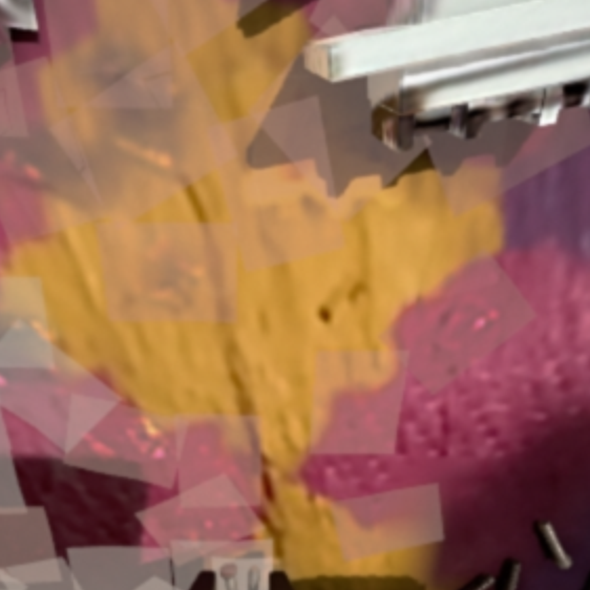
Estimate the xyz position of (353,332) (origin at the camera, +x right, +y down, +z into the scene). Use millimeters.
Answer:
(12, 9, 94)

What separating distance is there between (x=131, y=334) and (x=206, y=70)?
54 mm

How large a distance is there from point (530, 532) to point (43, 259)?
0.462ft

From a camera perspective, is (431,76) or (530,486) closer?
(431,76)

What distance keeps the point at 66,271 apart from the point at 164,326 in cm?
2.3

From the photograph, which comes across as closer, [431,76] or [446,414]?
[431,76]

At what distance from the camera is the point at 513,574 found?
0.375 ft

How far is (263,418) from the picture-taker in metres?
0.098

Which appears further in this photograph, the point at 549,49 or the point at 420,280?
the point at 420,280

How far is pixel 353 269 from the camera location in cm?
9.0

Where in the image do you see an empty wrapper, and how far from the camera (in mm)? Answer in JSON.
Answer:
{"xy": [19, 360], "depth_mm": 86}

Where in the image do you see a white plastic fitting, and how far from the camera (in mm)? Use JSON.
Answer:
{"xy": [530, 47], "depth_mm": 64}

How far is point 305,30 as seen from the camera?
3.09 inches

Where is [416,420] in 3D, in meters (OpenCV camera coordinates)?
(0.029, 0.032, 0.102)

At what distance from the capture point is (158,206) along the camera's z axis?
0.083 m

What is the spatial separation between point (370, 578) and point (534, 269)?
9.4 centimetres

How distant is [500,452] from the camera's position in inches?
4.19

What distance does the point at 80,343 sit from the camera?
3.49 inches

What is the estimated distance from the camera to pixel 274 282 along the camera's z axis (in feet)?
0.293
